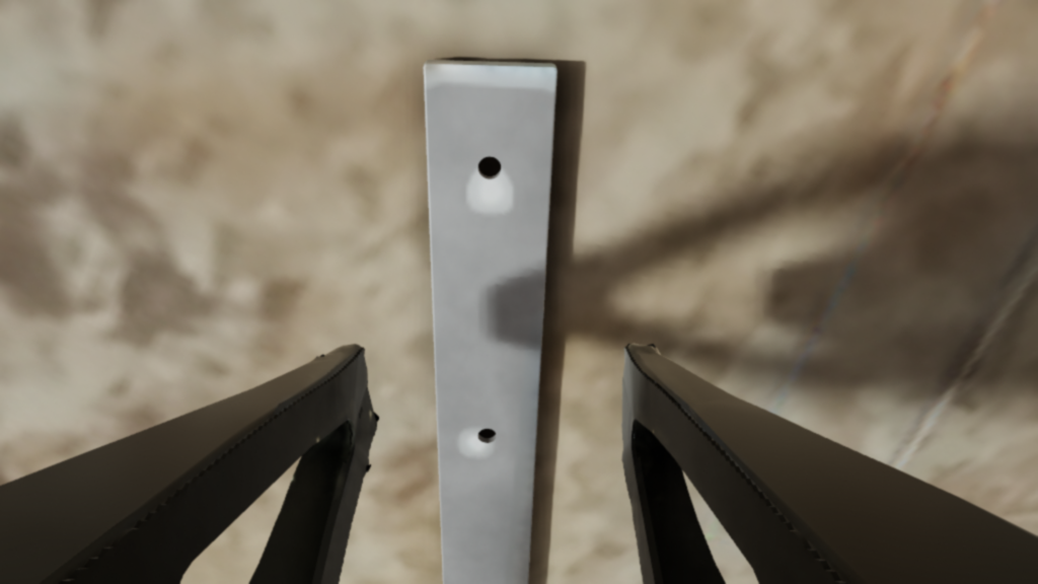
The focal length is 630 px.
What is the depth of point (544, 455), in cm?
15.2
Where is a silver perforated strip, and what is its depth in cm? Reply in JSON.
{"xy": [503, 323], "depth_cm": 12.9}
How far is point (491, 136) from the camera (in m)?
0.111
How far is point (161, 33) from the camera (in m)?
0.106
